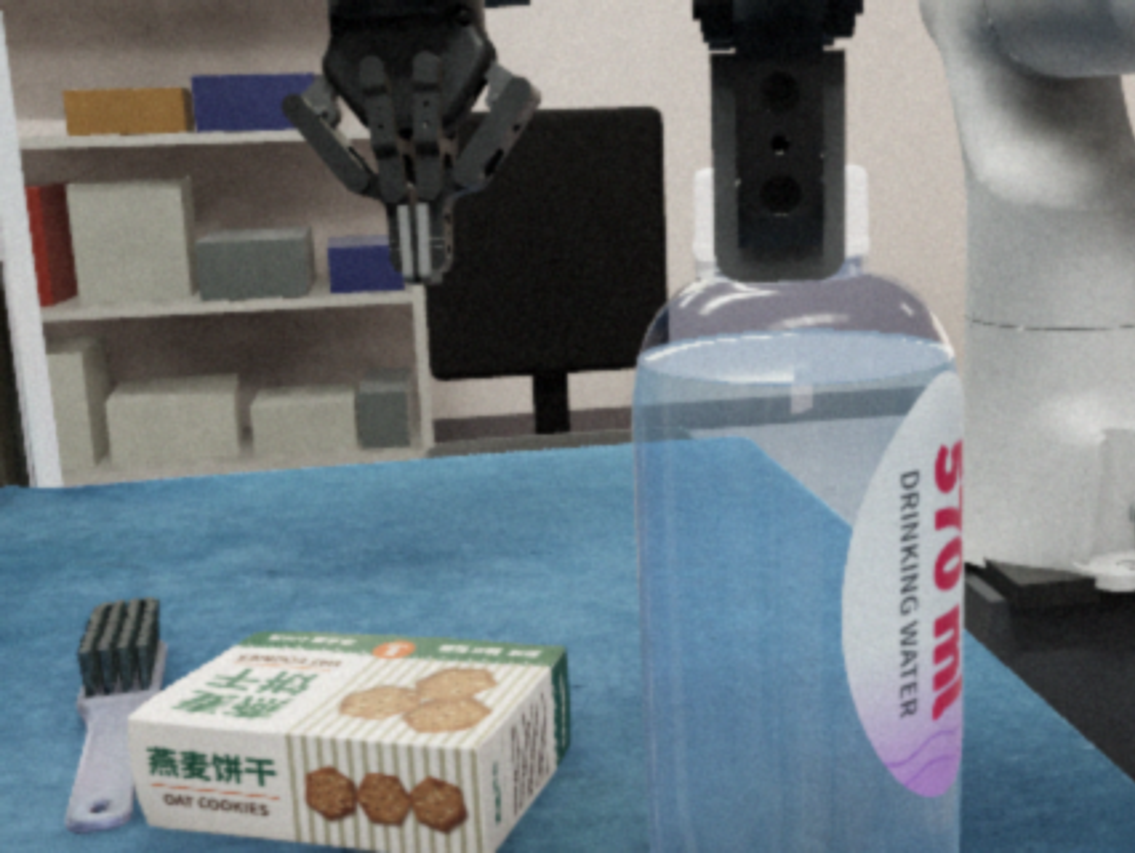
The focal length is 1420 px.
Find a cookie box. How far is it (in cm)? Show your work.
Location: (254, 715)
Opposite edges: (127, 733), (567, 750)
Size in the image = √((567 − 127)² + (750 − 733)²) = 440 px
True size ≈ 17.4 cm
Depth = focal length × true size ÷ size in the image = 1420 × 17.4 ÷ 440 = 56.2 cm
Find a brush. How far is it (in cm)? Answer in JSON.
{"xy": [139, 654], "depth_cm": 67.0}
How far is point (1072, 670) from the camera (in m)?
0.819
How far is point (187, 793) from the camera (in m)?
0.558
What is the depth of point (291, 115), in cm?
68.9
